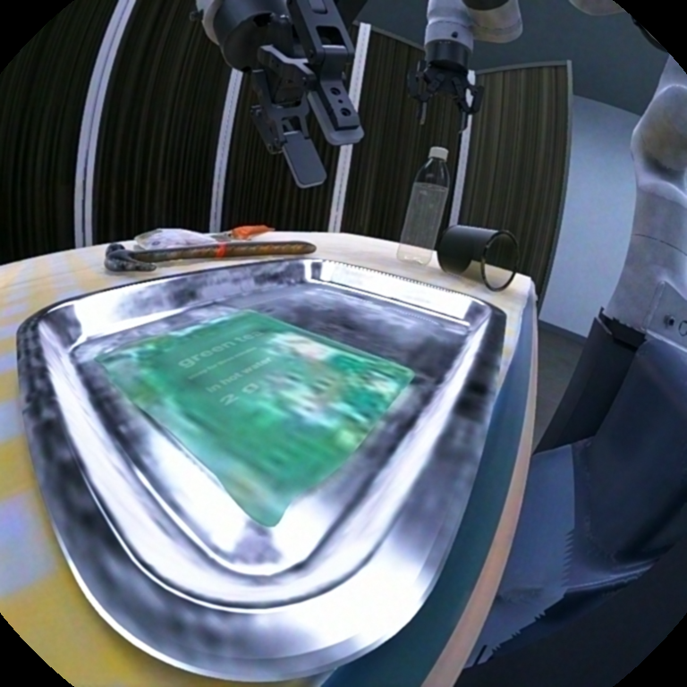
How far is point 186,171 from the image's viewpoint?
79.6cm

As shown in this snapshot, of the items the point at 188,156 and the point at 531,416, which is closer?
the point at 531,416

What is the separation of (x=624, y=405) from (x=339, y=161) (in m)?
1.247

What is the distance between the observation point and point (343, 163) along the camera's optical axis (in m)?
1.103

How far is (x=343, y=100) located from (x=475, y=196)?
4.744 ft

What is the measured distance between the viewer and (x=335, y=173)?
112.0cm

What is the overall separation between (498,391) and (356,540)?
0.107 meters

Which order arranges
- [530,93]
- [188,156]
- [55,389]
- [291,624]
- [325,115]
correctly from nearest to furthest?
[291,624], [55,389], [325,115], [188,156], [530,93]

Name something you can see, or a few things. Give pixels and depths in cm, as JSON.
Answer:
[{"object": "green flat packet", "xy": [292, 420], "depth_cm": 8.1}, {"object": "clear bottle", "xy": [409, 250], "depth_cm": 47.6}, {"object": "black mesh pen holder", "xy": [466, 260], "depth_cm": 37.9}]

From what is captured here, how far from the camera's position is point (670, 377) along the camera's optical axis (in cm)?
14.6

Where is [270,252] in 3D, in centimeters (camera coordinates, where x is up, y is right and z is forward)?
(11.8, -9.5, 37.2)

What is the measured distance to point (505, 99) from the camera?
0.962 m

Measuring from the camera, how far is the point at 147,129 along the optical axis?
2.022ft

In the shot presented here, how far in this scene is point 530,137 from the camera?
36.72 inches

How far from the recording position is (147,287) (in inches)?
5.60

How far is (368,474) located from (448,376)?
0.068 metres

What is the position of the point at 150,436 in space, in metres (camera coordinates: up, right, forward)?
(-0.026, -0.055, 0.071)

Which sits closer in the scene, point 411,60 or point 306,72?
point 306,72
